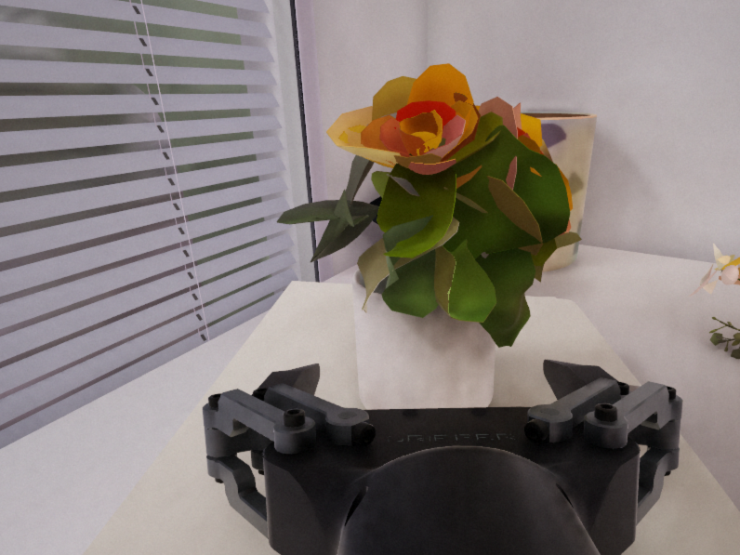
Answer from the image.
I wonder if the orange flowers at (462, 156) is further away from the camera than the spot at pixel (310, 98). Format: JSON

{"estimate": false}

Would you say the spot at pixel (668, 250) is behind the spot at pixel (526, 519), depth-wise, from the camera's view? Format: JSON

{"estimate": true}

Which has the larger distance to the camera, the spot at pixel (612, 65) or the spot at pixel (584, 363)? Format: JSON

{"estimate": "spot at pixel (612, 65)"}

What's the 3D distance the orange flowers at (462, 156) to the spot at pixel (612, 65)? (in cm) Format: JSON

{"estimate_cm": 58.5}

